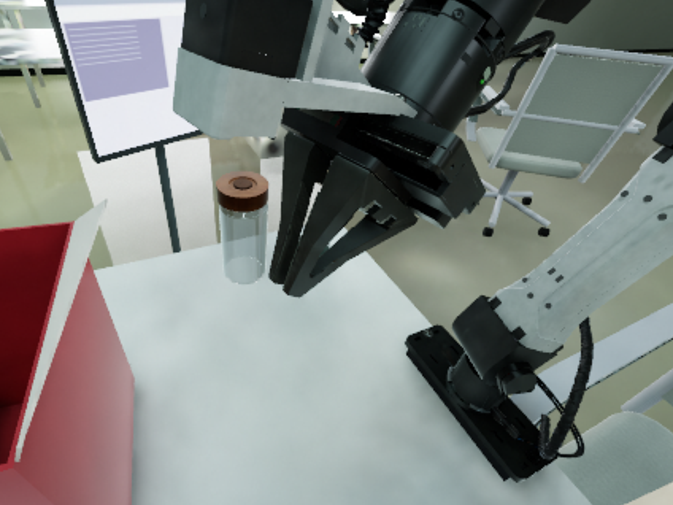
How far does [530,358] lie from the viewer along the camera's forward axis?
1.304 feet

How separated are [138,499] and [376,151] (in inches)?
16.59

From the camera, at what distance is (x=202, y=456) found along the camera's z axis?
39.9 centimetres

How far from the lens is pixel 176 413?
1.400 ft

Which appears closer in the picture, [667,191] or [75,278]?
[75,278]

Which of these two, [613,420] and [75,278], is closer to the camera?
[75,278]

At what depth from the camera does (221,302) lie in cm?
56.8

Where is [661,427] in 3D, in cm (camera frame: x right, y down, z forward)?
(69.1, 37.8, 90.4)

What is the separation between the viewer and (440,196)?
153 mm

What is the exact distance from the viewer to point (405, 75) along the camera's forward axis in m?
0.16

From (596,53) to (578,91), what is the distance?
0.16m

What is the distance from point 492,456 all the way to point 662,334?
0.52 metres

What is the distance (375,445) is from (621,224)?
34.0cm

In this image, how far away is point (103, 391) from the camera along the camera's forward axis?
306 millimetres

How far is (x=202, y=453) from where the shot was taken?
40.1 cm

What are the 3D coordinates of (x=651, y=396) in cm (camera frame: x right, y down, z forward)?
(69.7, 32.0, 93.3)

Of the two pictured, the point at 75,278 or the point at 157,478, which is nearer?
the point at 75,278
